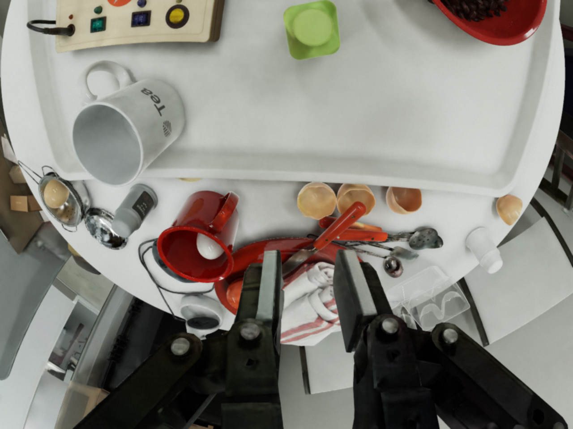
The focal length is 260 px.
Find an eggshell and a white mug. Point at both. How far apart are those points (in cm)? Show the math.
Eggshell: pixel (321, 201), depth ≈ 31.4 cm
White mug: pixel (128, 146), depth ≈ 24.5 cm
Difference across the image ≈ 22.4 cm
Depth difference = 31.4 - 24.5 = 6.9 cm
Distance = sqrt(difference across the image^2 + depth difference^2) = sqrt(22.4^2 + 6.9^2) = 23.4 cm
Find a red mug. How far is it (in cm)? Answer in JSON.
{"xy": [197, 210], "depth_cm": 28.1}
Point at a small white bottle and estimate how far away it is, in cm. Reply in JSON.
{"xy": [480, 236], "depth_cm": 33.0}
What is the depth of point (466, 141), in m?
0.26
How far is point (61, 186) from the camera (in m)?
0.28
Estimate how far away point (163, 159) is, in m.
0.28
